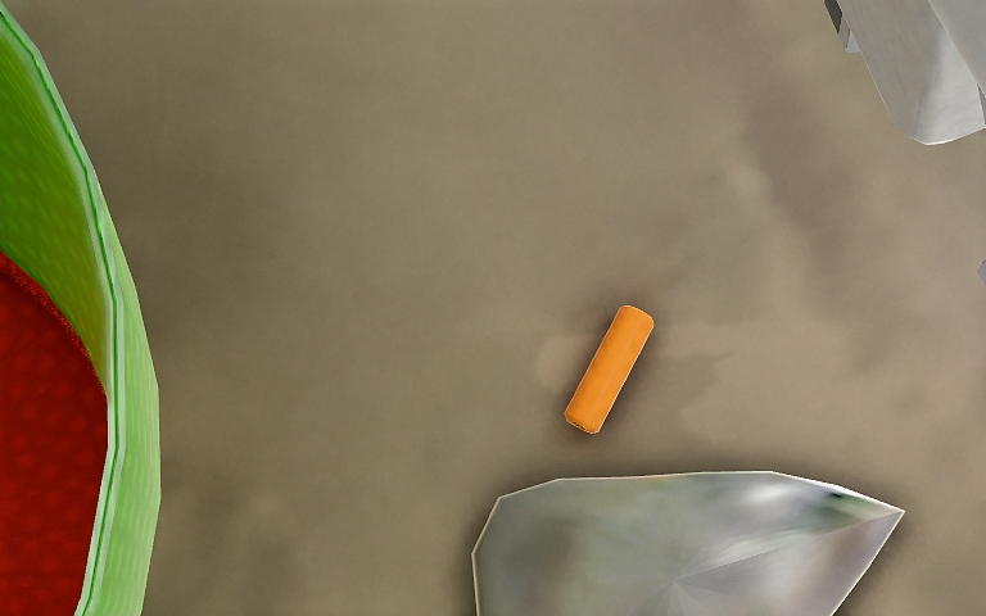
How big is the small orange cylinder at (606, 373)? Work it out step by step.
Physical size ≈ 4.4 cm
Edges: (578, 427), (640, 310)
Size in pixels = √((640 − 578)² + (427 − 310)²) = 132 px
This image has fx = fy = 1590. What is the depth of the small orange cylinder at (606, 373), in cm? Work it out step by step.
Depth = focal length × physical size / size in pixels = 1590 × 4.4 / 132 = 53.0 cm
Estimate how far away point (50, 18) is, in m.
0.591
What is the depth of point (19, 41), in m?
0.377
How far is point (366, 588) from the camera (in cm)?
52.6
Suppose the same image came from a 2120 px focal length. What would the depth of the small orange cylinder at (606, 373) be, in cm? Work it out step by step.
Depth = focal length × physical size / size in pixels = 2120 × 4.4 / 132 = 70.7 cm
